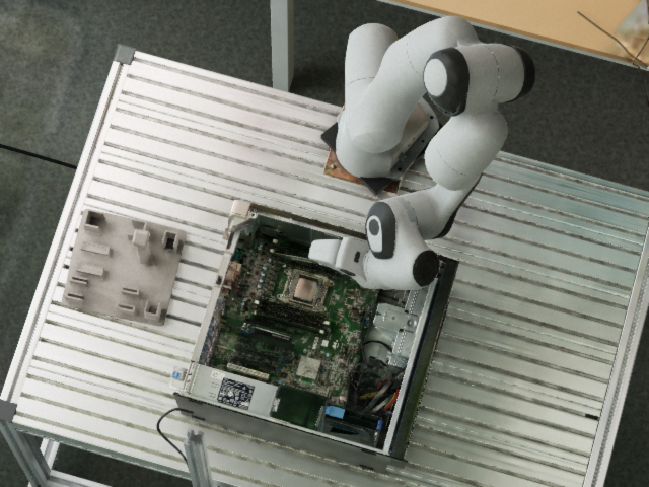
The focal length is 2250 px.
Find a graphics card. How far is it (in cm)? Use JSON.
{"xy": [273, 339], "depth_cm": 445.9}
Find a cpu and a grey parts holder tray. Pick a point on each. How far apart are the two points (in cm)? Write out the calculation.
Cpu: pixel (303, 291), depth ~ 454.8 cm
Grey parts holder tray: pixel (132, 251), depth ~ 459.4 cm
Offset in the image plane ~ 36.0 cm
Depth offset = 459.4 - 454.8 = 4.6 cm
Total distance = sqrt(offset in the image plane**2 + depth offset**2) = sqrt(36.0**2 + 4.6**2) = 36.3 cm
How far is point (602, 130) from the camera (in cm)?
553.6
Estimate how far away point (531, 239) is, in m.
4.618
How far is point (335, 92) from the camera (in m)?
5.558
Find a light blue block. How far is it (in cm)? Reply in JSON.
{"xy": [335, 414], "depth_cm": 433.1}
